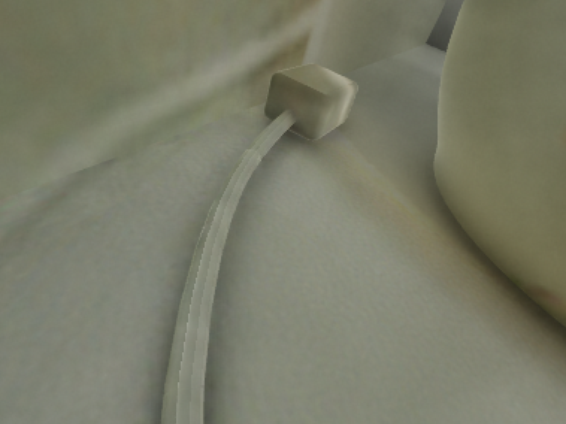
| estimated depth of the point at <471, 73> | 8.3 cm |
| the point at <166, 420> distance from viewpoint | 4.0 cm |
| the point at <274, 81> depth | 12.0 cm |
| distant one of the point at <457, 87>, the point at <521, 135> | the point at <457, 87> |
| depth at the point at <278, 112> | 12.5 cm |
| camera-to-point at <499, 161> distance | 7.6 cm |
